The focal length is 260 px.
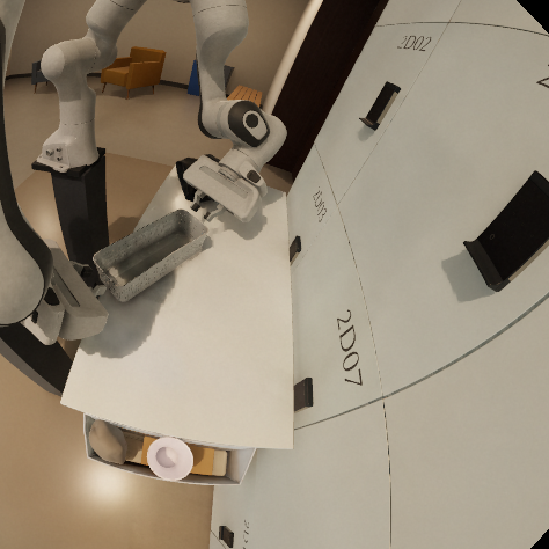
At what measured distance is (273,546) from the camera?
31.3cm

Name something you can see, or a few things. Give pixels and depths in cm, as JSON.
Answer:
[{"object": "grey basket", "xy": [154, 248], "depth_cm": 54.0}, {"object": "cup", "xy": [169, 461], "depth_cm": 47.9}]

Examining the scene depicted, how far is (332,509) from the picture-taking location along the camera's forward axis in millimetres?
251

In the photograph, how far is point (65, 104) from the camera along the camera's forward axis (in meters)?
0.439

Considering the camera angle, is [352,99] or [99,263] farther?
[352,99]

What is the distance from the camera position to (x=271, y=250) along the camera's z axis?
687 mm

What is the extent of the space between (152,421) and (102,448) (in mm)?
177

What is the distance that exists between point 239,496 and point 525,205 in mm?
848

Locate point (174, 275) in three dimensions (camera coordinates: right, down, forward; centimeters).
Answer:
(-20.8, 0.1, 52.2)

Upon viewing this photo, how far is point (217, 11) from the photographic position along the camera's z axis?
308 millimetres

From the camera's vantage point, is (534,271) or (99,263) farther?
(99,263)

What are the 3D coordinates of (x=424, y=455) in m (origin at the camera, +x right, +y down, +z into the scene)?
(0.147, 0.170, 0.182)

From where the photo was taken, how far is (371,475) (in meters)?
0.229

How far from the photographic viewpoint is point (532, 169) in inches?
5.61

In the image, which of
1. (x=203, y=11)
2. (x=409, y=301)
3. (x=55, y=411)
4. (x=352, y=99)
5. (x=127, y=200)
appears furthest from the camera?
(x=127, y=200)

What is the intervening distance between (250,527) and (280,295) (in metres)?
0.587

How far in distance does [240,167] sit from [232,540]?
99.1 centimetres

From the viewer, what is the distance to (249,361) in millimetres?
468
